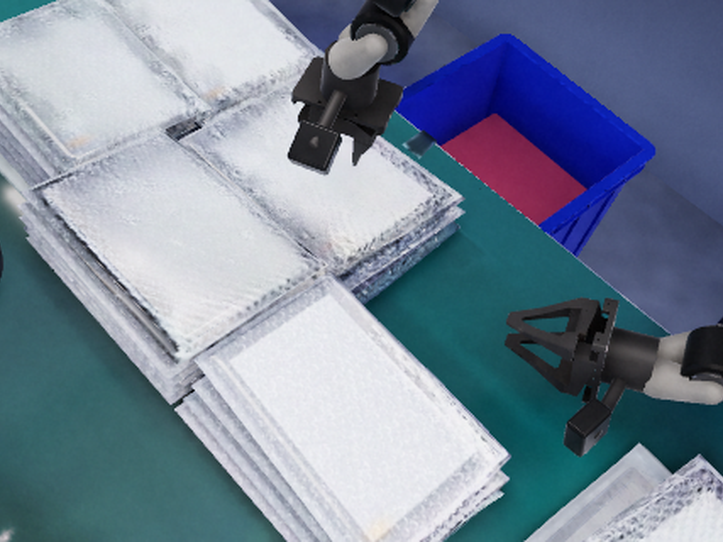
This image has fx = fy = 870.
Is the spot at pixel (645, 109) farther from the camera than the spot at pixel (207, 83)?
Yes.
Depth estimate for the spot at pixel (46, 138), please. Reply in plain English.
Measured from the camera, the spot at pixel (46, 138) is 97.6 centimeters away.
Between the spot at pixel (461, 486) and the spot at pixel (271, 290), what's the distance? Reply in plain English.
distance from the spot at pixel (461, 486) to the spot at pixel (271, 290) is roughly 26.8 centimeters
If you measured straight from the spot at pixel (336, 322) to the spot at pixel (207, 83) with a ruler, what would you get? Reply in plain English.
The spot at pixel (207, 83) lies at a distance from the spot at pixel (336, 322) of about 37.5 centimeters.
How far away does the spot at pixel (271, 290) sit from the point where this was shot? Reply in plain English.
The scene depth at the spot at pixel (271, 290) is 88.1 centimeters.
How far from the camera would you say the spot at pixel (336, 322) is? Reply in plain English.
The distance from the camera to the spot at pixel (336, 322) is 89.4 centimeters.
